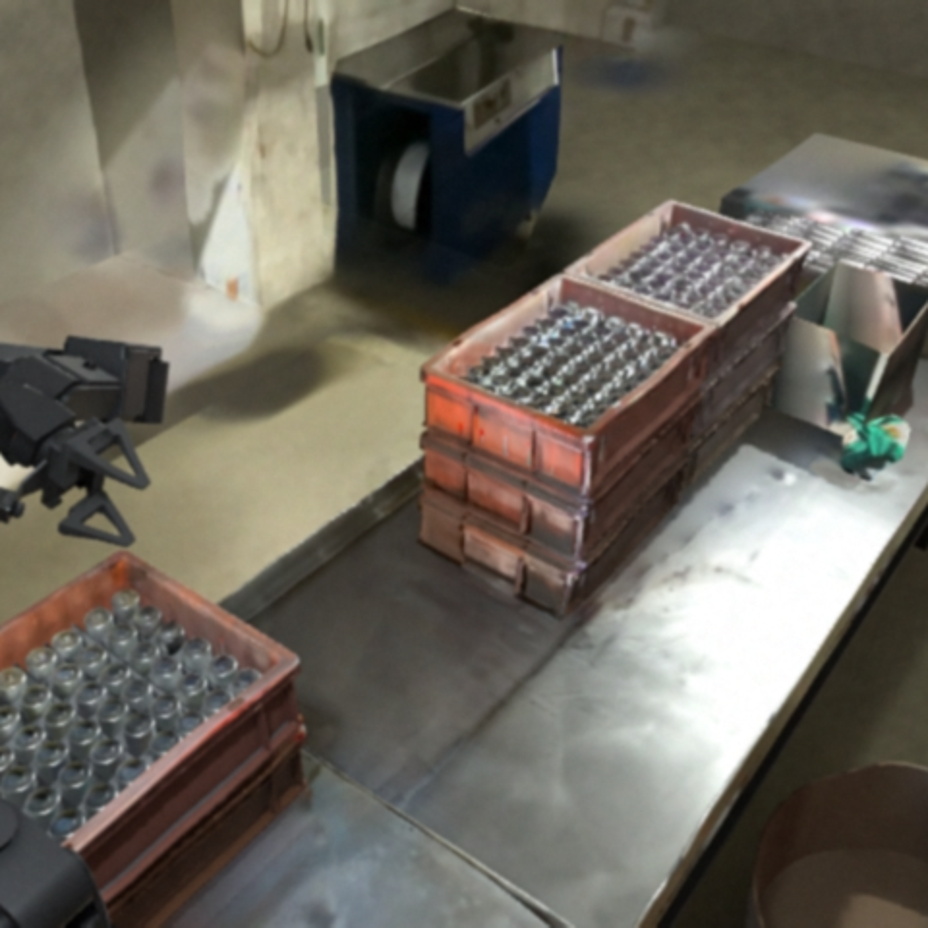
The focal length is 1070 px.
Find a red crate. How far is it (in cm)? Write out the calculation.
Pixel: (468, 412)
Endpoints: (466, 331), (664, 421)
Apparent span = sqrt((664 - 466)^2 + (421 - 331)^2) = 217 px
Actual span: about 34.6 cm
Depth = focal length * actual span / apparent span = 1070 * 34.6 / 217 = 170.6 cm
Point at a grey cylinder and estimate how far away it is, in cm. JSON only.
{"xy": [72, 787], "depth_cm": 109.4}
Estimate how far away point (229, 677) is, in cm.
122.5
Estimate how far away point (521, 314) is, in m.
1.79
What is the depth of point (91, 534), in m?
1.17
